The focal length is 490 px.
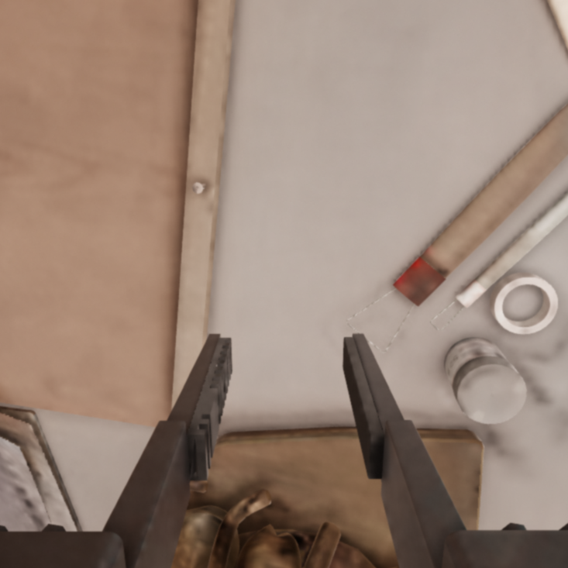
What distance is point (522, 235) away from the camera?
0.359m

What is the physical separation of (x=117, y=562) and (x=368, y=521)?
412 millimetres

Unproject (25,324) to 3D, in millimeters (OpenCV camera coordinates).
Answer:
(-225, 35, 429)

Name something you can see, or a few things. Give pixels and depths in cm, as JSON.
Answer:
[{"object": "white tape roll", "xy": [520, 278], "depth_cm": 36.1}]

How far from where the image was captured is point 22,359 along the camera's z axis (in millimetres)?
440

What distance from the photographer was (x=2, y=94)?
373 mm

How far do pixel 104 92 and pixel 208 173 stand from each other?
0.332 feet

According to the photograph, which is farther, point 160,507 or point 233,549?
point 233,549

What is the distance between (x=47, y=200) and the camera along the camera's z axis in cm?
39.4

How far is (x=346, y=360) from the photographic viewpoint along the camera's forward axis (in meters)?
0.151

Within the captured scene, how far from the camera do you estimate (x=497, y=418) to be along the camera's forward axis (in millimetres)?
353

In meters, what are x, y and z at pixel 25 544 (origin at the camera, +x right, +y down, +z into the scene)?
(-0.033, 0.034, 0.064)

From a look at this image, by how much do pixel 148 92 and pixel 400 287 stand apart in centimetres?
24.0

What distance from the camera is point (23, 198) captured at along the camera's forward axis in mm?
396

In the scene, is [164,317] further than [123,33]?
Yes

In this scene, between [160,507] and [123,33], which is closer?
[160,507]

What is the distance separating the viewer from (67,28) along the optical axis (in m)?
0.353

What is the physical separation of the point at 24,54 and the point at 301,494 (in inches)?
16.39
